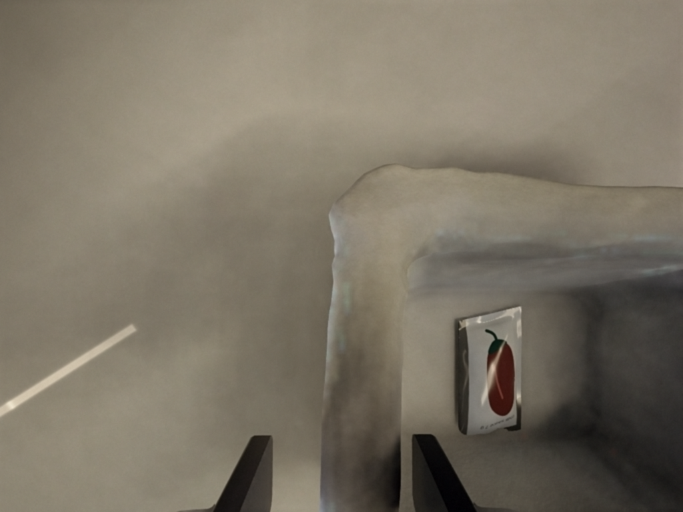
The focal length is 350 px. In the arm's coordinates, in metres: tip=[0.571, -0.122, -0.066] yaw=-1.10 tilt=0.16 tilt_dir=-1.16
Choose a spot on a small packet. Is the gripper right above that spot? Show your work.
Small packet: at (478, 383)
Going straight down, the gripper lands at: (336, 441)
Error right in the picture ≈ 0.077 m
Error up in the picture ≈ -0.001 m
Picture right, in the arm's axes = (cos(yaw), sin(yaw)) = (cos(-1.10), sin(-1.10)) = (0.454, -0.891)
Picture up, in the arm's axes = (-sin(yaw), cos(yaw)) = (0.891, 0.454)
Move = error right · picture right + error up · picture up = 0.077 · (0.454, -0.891) + (-0.001) · (0.891, 0.454) = (0.034, -0.069) m
New position = tip + move = (0.571, -0.122) + (0.034, -0.069) = (0.605, -0.191) m
Length of the move = √(0.034² + (-0.069)²) = 0.077 m
Lined up (within 0.02 m)? 0.077 ≥ 0.02, so no
